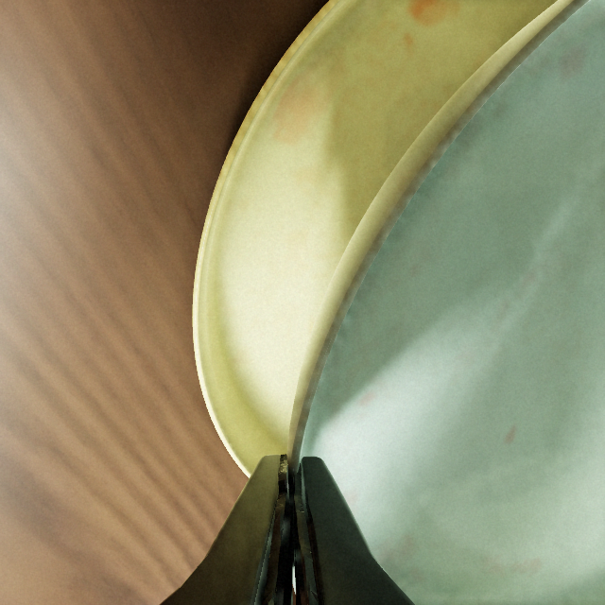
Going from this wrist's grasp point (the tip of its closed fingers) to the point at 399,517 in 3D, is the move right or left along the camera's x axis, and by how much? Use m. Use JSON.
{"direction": "right", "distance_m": 0.024}

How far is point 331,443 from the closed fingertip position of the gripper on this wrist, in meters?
0.02

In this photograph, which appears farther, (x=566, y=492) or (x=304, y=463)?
(x=566, y=492)

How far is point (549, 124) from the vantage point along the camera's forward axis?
9.8 centimetres

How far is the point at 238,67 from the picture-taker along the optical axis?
0.13 meters

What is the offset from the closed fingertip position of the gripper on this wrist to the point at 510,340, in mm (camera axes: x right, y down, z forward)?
(44, -23, 19)

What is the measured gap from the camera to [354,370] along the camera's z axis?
4.21 inches

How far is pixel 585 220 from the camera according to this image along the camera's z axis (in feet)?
0.36

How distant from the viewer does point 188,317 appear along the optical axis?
5.91 inches

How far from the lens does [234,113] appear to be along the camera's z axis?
0.13 m

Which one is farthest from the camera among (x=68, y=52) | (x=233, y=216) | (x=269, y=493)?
(x=233, y=216)

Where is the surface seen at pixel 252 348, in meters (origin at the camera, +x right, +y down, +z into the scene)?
(-0.014, 0.012, 0.157)

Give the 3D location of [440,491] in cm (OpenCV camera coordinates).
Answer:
(3.1, 4.3, 13.1)

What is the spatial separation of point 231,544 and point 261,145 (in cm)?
9.1

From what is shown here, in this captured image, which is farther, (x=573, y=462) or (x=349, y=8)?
(x=573, y=462)

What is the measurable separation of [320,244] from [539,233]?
0.06m

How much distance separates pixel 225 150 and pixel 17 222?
48 millimetres

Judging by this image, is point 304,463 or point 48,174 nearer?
point 304,463

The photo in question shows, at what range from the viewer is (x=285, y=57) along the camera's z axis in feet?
0.35

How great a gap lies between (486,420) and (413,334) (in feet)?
0.11

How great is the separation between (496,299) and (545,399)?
3.4 cm

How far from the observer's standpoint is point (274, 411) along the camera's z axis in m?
0.17

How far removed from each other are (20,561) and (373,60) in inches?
6.61

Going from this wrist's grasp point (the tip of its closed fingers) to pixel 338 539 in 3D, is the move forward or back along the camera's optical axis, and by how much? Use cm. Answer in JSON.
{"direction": "back", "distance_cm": 3.1}

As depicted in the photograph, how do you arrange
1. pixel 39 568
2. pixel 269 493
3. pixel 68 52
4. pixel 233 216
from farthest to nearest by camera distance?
pixel 39 568, pixel 233 216, pixel 68 52, pixel 269 493

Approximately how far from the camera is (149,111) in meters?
0.12

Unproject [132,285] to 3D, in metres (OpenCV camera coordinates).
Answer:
(-0.042, -0.004, 0.141)
